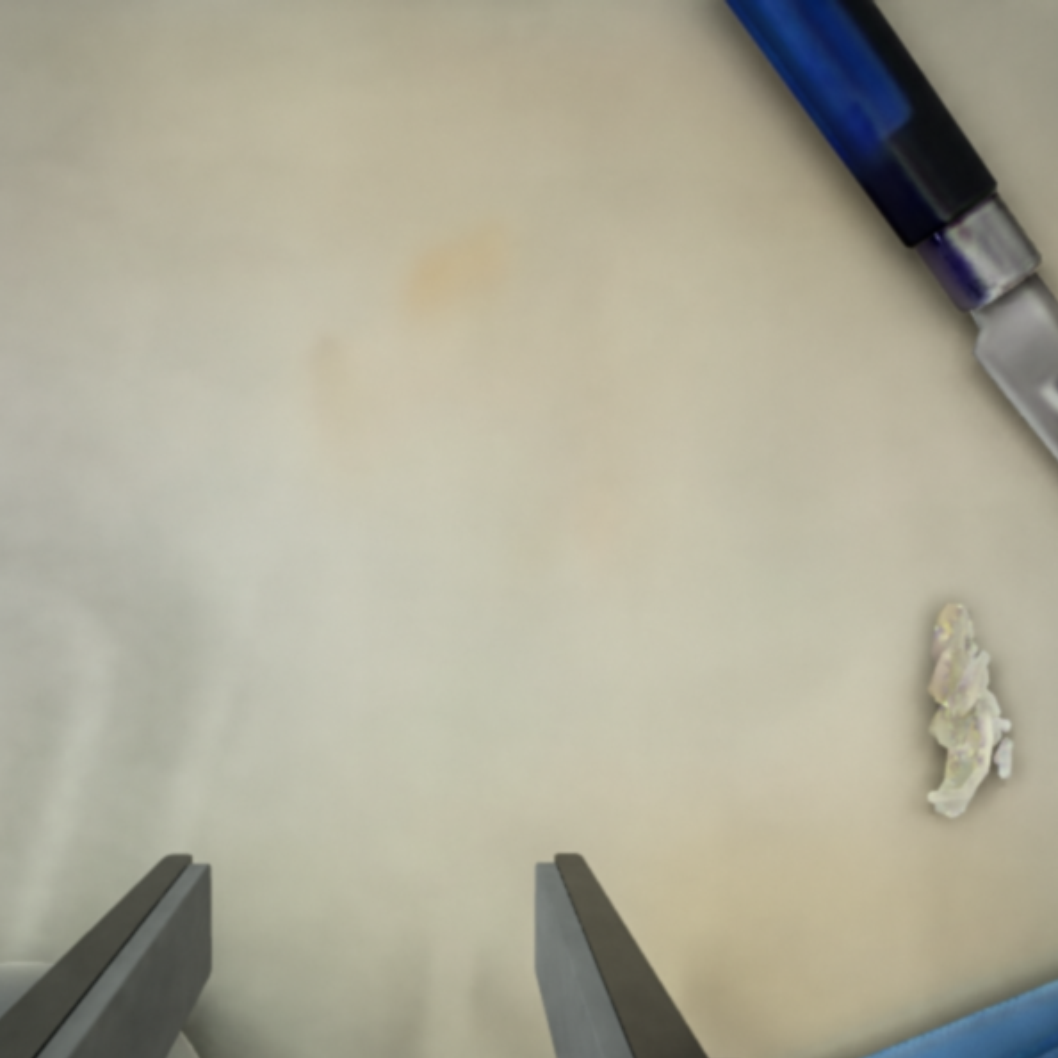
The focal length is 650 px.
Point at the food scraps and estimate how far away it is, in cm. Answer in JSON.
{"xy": [966, 734], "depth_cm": 17.8}
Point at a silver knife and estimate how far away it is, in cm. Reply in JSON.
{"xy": [985, 271], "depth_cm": 17.4}
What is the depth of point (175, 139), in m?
0.193
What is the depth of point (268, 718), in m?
0.189
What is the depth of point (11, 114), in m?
0.194
